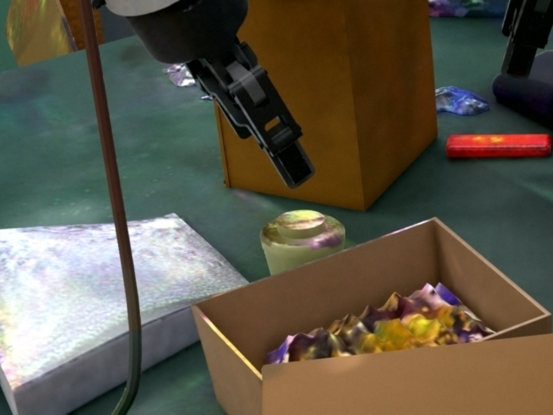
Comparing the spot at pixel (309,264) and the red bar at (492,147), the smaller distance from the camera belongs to the spot at pixel (309,264).
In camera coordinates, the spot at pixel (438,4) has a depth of 1.66 m.
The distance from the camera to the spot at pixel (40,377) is 1.17 m.
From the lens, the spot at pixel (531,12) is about 1.30 m away.
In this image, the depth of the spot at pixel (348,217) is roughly 1.38 m.
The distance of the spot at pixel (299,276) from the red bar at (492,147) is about 0.30 m.
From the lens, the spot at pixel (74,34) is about 2.73 m away.
